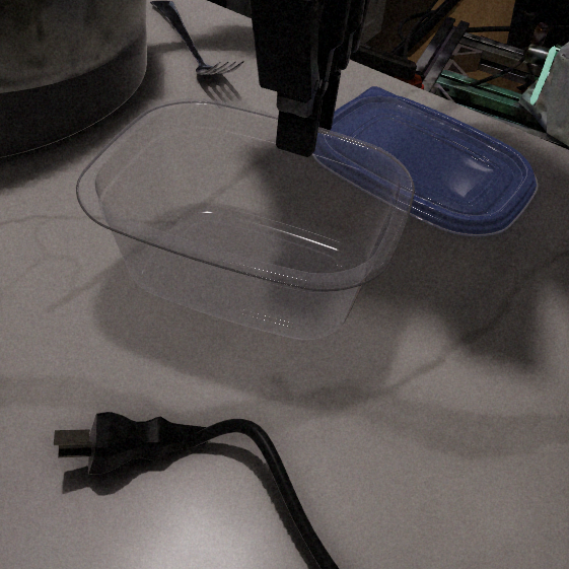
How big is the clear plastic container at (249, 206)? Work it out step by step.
True size: about 15.2 cm
Edges: (86, 166), (391, 260)
Apparent size = sqrt((391 - 86)^2 + (260 - 166)^2) = 319 px
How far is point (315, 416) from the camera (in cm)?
30.4
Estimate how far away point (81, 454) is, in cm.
26.1
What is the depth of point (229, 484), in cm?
27.4
